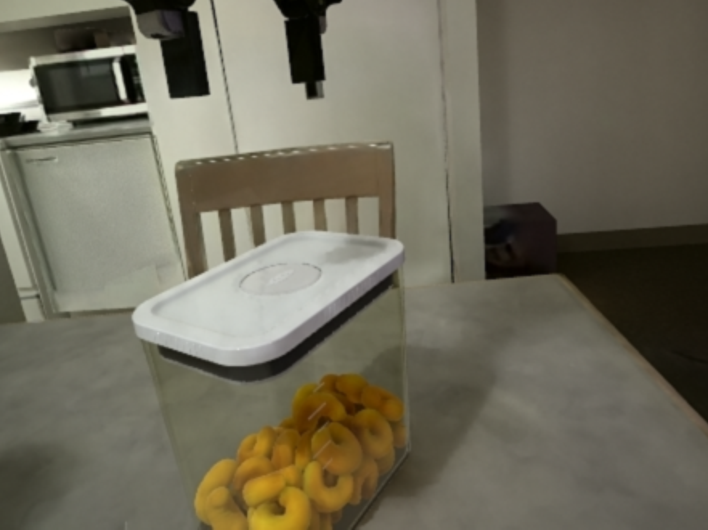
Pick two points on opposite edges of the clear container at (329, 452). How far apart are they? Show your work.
Physical size ≈ 15.3 cm
Edges: (173, 455), (407, 389)
Apparent size = √((407 - 173)² + (455 - 389)²) = 243 px
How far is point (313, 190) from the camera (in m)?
1.000
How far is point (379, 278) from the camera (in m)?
0.315
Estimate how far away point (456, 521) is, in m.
0.328
